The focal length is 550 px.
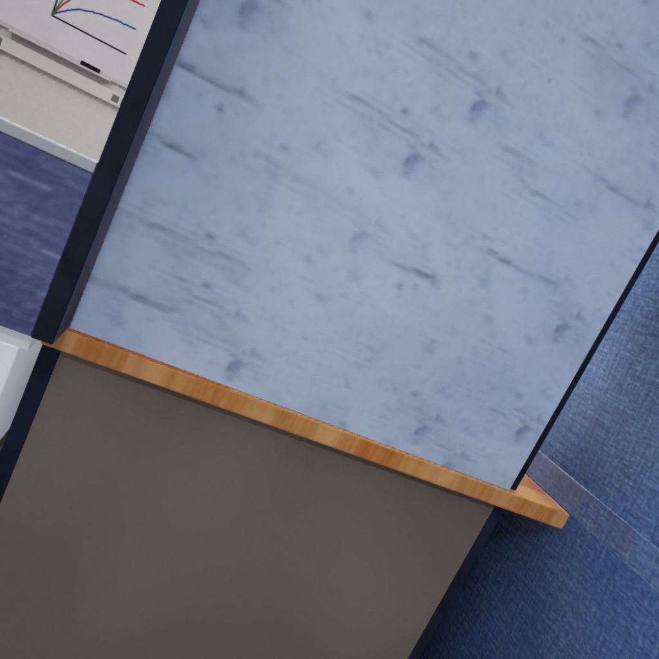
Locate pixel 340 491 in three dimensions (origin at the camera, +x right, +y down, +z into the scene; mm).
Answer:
(8, 120, 410)

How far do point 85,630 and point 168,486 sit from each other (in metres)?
0.128

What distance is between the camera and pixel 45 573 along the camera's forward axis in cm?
38.2

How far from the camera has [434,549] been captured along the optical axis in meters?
0.441

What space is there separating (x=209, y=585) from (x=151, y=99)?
332 millimetres

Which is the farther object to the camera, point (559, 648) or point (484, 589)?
point (484, 589)

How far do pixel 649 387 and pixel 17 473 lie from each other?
460 mm

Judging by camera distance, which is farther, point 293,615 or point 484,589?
point 484,589

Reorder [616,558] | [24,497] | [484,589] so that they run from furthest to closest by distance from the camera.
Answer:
[484,589], [616,558], [24,497]

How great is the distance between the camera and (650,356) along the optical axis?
441mm

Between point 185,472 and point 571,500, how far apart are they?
0.308m

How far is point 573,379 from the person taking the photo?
1.391 ft

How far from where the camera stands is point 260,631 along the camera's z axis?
1.411ft

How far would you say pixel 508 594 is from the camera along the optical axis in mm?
479

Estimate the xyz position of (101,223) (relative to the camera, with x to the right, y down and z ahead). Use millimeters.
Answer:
(-122, -56, 295)

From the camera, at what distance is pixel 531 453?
0.435 meters

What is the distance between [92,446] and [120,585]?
0.111 meters

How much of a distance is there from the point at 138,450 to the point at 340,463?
141 millimetres

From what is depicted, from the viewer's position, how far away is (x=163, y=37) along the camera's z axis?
0.274 m

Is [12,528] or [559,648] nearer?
[12,528]

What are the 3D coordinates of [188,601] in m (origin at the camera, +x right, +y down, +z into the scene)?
(-0.105, 0.201, 0.410)

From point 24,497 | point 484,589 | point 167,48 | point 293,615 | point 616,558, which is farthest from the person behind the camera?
point 484,589

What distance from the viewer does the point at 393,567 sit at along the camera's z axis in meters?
0.438
